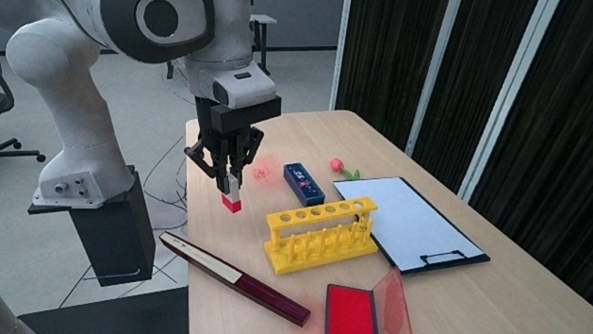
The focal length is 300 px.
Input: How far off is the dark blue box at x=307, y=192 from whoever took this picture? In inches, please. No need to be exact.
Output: 29 inches
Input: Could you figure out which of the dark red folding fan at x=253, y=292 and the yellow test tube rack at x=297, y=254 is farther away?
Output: the yellow test tube rack
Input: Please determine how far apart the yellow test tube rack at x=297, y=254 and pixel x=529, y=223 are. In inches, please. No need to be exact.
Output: 35 inches
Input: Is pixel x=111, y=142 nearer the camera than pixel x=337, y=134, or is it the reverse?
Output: pixel x=111, y=142
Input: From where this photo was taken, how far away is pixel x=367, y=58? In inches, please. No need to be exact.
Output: 58 inches
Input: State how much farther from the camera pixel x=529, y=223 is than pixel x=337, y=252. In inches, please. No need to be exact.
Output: 18 inches
